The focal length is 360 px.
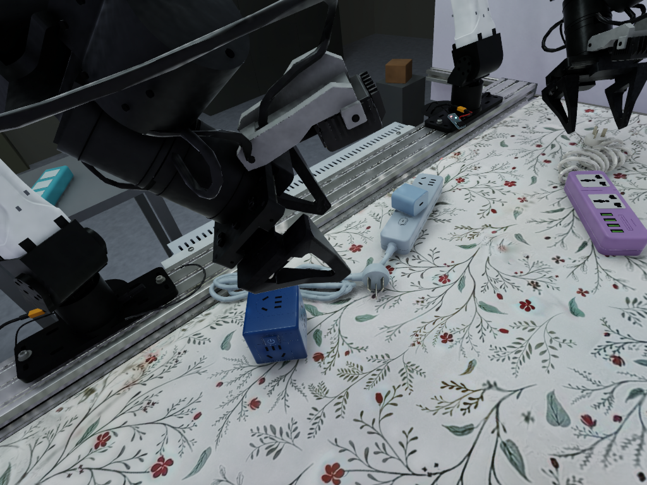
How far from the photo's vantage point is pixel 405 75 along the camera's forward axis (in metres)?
1.41

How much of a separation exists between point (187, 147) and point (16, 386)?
1.433ft

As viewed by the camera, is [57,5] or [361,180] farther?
[361,180]

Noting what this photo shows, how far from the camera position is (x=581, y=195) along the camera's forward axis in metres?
0.51

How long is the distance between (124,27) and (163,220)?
73.5 cm

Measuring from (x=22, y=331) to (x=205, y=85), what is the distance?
1.92m

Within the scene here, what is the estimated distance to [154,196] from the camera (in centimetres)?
77.9

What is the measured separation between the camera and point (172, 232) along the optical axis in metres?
0.84

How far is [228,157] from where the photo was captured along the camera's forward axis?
9.11 inches

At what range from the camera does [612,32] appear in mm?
463

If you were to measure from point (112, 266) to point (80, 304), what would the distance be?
5.119 feet

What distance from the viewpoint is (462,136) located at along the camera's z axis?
0.78 metres

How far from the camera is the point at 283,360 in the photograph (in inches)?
15.95

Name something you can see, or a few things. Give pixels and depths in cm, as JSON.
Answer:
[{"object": "blue-grey power strip", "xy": [400, 243], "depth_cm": 49.2}, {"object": "purple power strip", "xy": [611, 213], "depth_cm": 46.7}, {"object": "light blue plug", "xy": [400, 199], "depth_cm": 51.5}, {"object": "dark blue cube", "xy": [282, 311], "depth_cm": 38.5}]

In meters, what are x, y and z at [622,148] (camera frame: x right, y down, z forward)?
(0.474, -0.149, 0.575)

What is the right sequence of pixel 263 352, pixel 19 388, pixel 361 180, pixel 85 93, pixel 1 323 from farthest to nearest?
pixel 1 323 > pixel 361 180 > pixel 19 388 > pixel 263 352 > pixel 85 93

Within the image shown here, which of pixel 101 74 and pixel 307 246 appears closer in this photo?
pixel 101 74

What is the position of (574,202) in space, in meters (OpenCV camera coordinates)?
(0.364, -0.058, 0.527)
